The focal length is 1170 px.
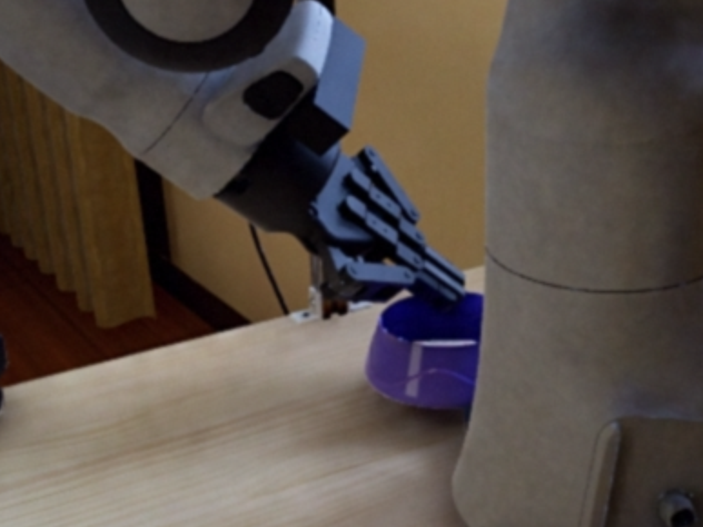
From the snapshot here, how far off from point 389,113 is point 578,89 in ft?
3.85

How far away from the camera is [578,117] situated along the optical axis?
47.9cm

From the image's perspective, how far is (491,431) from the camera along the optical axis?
56.5cm

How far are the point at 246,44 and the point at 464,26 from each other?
0.95 m

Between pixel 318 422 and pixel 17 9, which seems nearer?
pixel 17 9

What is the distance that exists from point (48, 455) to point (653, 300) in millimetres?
377

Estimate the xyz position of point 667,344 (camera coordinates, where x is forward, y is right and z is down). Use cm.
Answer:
(51.3, 13.7, 3.5)

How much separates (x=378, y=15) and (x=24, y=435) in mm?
1026

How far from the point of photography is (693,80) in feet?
1.57

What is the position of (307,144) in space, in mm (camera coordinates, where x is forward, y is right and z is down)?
(630, -24, -64)

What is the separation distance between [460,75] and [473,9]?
8.9cm

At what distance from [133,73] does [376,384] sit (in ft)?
0.77

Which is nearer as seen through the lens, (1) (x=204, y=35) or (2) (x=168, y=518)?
(1) (x=204, y=35)

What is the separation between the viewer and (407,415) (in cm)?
71.8

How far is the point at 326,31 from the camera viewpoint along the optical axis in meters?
0.64

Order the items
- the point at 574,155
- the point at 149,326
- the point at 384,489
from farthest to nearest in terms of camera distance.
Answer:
the point at 149,326 → the point at 384,489 → the point at 574,155

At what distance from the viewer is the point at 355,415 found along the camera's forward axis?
2.363 ft

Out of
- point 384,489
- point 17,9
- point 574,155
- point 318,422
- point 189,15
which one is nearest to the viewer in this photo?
point 574,155

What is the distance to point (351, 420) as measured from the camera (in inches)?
28.13

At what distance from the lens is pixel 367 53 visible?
165.4cm

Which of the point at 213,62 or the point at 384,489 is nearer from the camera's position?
the point at 213,62

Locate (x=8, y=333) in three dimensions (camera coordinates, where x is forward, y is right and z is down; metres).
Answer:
(2.419, -0.723, 0.147)

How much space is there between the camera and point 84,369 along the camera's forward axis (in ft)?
2.59
